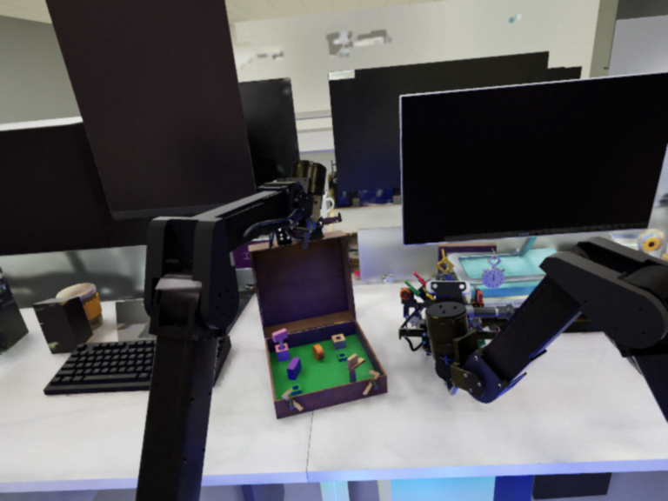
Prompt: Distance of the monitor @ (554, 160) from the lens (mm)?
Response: 864

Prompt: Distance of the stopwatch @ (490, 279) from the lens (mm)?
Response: 821

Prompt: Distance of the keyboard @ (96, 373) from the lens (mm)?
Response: 877

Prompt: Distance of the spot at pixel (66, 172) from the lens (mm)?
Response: 1166

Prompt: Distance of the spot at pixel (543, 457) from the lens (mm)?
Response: 631

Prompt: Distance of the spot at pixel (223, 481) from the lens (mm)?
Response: 659

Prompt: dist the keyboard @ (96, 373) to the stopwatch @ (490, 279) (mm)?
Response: 837

